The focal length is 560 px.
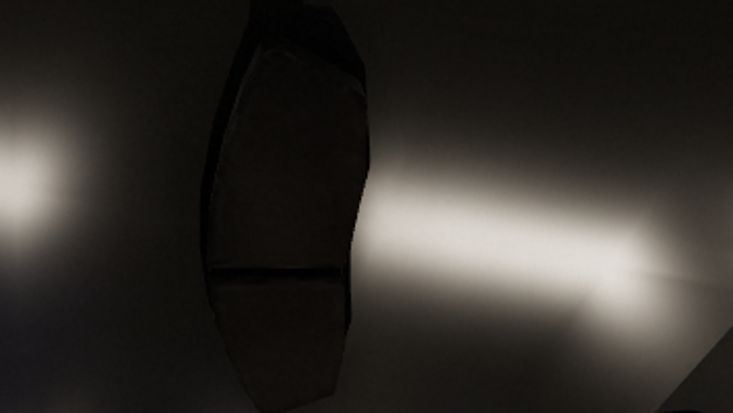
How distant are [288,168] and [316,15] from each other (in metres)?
0.030

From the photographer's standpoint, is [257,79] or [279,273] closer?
[257,79]

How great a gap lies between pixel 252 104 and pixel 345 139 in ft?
0.064

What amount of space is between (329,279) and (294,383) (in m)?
0.036

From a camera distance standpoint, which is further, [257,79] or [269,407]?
[269,407]

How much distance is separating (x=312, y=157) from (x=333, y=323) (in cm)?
4.6

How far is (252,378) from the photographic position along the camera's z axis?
14.4 cm

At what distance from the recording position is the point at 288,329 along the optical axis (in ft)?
0.448

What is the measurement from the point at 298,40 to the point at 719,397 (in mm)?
1756

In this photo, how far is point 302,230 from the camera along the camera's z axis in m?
0.122

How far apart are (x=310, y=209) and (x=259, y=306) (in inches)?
1.16

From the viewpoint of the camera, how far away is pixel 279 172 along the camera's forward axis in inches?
4.46

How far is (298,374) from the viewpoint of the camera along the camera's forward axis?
5.74 inches

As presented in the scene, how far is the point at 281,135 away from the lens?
0.358 feet

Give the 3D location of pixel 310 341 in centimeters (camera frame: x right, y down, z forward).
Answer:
(-1.5, 3.4, 14.0)

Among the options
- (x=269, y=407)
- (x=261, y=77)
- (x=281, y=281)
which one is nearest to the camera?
(x=261, y=77)

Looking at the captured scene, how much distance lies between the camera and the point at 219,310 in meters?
0.130

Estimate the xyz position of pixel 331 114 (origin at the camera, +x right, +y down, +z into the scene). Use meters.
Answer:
(-0.008, -0.018, 0.109)

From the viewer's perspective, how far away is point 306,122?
10.9 cm

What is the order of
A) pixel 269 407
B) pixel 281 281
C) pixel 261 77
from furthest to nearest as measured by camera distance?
pixel 269 407 > pixel 281 281 > pixel 261 77

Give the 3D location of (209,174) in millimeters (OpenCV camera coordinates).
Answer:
(-36, -7, 121)

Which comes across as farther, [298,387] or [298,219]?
[298,387]

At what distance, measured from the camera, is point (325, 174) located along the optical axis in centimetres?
11.5
